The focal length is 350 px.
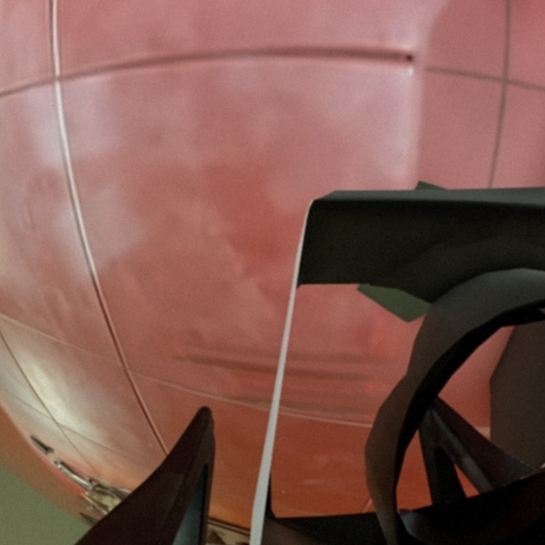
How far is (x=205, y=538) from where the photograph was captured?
0.300ft

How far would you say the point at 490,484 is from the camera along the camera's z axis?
6.6 cm

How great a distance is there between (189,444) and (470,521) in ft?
0.285

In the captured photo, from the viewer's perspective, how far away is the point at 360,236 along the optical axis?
2.2cm

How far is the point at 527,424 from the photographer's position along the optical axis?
151 millimetres

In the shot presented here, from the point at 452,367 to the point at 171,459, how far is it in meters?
0.090

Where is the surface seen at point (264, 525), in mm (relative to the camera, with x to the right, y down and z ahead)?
(-1, 20, 22)

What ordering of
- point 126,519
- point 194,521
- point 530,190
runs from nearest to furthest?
point 530,190, point 126,519, point 194,521

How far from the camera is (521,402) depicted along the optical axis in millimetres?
168

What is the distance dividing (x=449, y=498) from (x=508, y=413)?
0.444ft

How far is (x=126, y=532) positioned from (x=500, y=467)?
3.54 inches

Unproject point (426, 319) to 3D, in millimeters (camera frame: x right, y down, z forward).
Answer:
(9, 3, 19)

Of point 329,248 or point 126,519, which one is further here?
point 126,519

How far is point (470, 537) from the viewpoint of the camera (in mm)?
18

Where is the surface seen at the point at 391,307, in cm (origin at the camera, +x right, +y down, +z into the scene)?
(7.9, 2.4, 22.6)

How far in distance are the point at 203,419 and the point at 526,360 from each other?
0.638 feet

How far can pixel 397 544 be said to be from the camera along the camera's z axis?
0.012m

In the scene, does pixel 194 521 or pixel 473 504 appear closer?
pixel 473 504

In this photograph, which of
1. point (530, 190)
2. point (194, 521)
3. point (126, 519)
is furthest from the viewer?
point (194, 521)

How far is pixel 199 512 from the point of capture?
0.094 meters

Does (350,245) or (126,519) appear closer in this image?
(350,245)

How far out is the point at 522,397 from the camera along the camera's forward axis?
0.170 m
